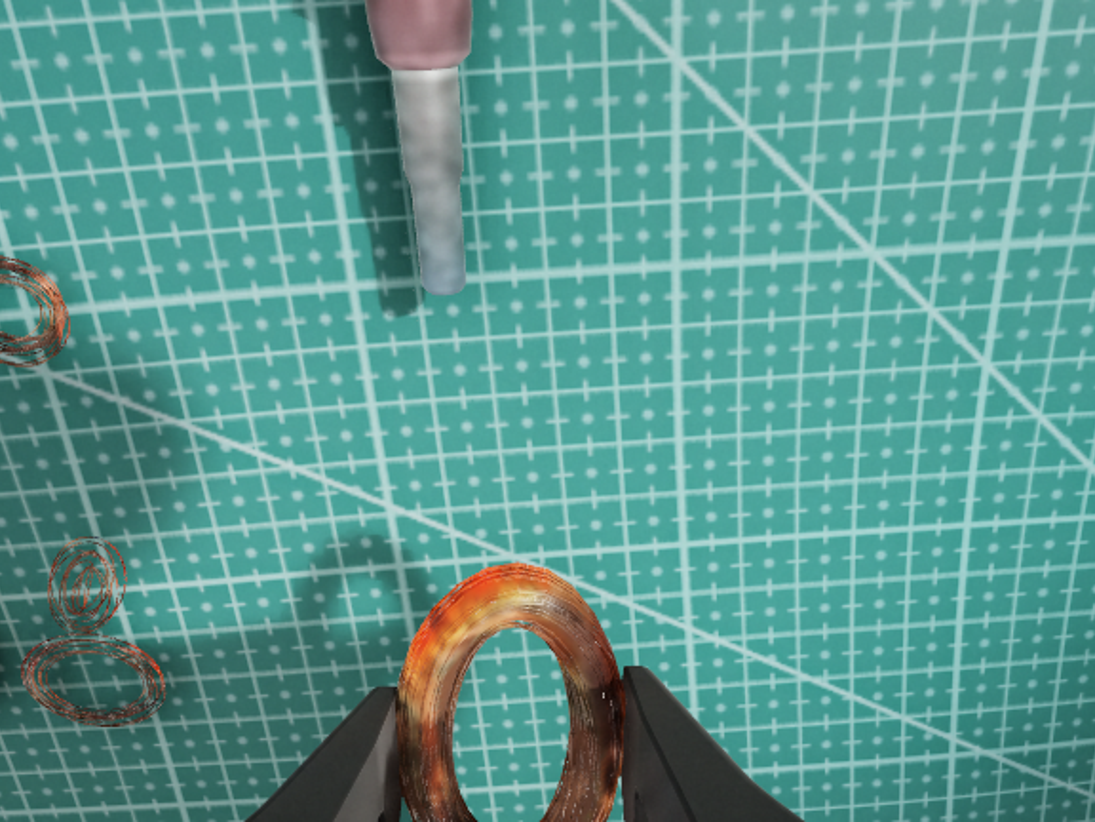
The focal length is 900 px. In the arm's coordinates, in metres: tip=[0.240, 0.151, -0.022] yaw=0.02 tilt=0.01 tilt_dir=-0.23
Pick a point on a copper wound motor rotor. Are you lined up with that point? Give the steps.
Copper wound motor rotor: at (400, 44)
Going straight down, the gripper lands at: (511, 514)
Error right in the image ≈ -0.013 m
Error up in the image ≈ 0.078 m
Image right, in the arm's axes = (cos(yaw), sin(yaw)) = (cos(0.02), sin(0.02)) = (1.000, 0.020)
Image up, in the arm's axes = (-sin(yaw), cos(yaw)) = (-0.020, 1.000)
Move = error right × image right + error up × image up = -0.013 × (1.000, 0.020) + 0.078 × (-0.020, 1.000) = (-0.015, 0.078) m
New position = tip + move = (0.240, 0.151) + (-0.015, 0.078) = (0.225, 0.229) m
Length of the move = √((-0.015)² + 0.078²) = 0.079 m
Lined up (within 0.02 m)? 0.079 ≥ 0.02, so no
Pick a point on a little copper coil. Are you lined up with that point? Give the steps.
Little copper coil: at (54, 333)
Going straight down, the gripper lands at: (511, 514)
Error right in the image ≈ -0.072 m
Error up in the image ≈ 0.034 m
Image right, in the arm's axes = (cos(yaw), sin(yaw)) = (cos(0.02), sin(0.02)) = (1.000, 0.020)
Image up, in the arm's axes = (-sin(yaw), cos(yaw)) = (-0.020, 1.000)
Move = error right × image right + error up × image up = -0.072 × (1.000, 0.020) + 0.034 × (-0.020, 1.000) = (-0.073, 0.033) m
New position = tip + move = (0.240, 0.151) + (-0.073, 0.033) = (0.167, 0.184) m
Length of the move = √((-0.073)² + 0.033²) = 0.080 m
Lined up (within 0.02 m)? 0.080 ≥ 0.02, so no
